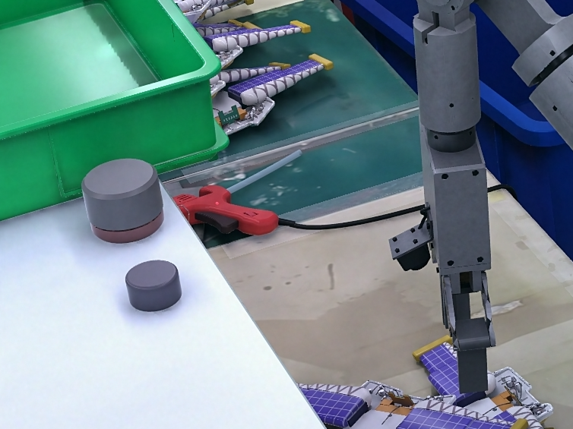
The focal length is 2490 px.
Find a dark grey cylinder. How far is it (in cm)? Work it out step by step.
Pixel: (156, 287)
Opposite edges: (127, 291), (179, 280)
Apparent size = sqrt((179 - 127)**2 + (291 - 280)**2) = 53 px
Real size ~ 3.9 cm
Distance from the camera = focal length * real size / apparent size = 2490 * 3.9 / 53 = 183.2 cm
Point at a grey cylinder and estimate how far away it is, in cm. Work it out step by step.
Pixel: (131, 199)
Opposite edges: (86, 208), (161, 193)
Apparent size = sqrt((161 - 86)**2 + (208 - 193)**2) = 76 px
Real size ~ 5.9 cm
Distance from the camera = focal length * real size / apparent size = 2490 * 5.9 / 76 = 193.3 cm
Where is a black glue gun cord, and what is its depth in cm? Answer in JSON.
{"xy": [378, 219], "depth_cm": 261.8}
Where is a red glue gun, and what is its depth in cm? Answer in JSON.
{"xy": [223, 217], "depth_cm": 261.8}
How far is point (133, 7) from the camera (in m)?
2.20
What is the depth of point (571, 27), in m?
1.81
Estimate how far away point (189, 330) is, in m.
1.83
